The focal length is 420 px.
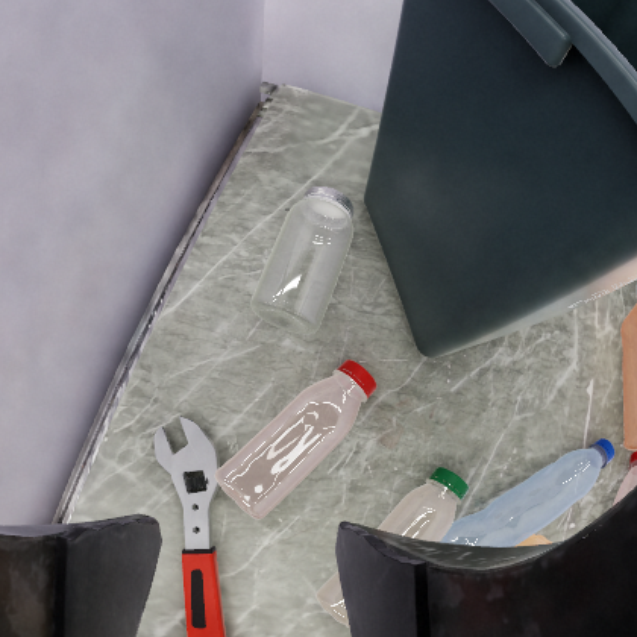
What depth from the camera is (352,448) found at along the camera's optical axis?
1.295 ft

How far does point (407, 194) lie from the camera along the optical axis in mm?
353

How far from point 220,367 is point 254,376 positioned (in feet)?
0.110

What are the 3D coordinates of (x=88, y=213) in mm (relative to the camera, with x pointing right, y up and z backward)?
(-167, 75, -270)

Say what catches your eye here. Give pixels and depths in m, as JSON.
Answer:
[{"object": "clear plastic bottle", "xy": [285, 299], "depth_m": 0.360}, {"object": "empty blue plastic bottle", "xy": [524, 513], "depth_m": 0.342}, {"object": "small pink plastic bottle", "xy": [272, 460], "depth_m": 0.330}, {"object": "dark green bin", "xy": [486, 229], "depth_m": 0.251}]

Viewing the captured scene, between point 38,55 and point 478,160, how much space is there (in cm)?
25.9

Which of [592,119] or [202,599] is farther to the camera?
[202,599]

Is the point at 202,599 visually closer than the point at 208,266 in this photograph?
Yes

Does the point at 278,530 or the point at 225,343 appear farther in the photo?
the point at 225,343

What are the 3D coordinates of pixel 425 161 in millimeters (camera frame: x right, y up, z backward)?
(84, 117, -301)

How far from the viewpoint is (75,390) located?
342 millimetres

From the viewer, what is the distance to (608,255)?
163 mm

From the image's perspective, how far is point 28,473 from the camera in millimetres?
292

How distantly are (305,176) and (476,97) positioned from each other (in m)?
0.297

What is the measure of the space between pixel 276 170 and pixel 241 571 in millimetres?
436

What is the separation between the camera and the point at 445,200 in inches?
11.48

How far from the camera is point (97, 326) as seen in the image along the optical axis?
1.146 ft

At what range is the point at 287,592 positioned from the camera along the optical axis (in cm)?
34.4
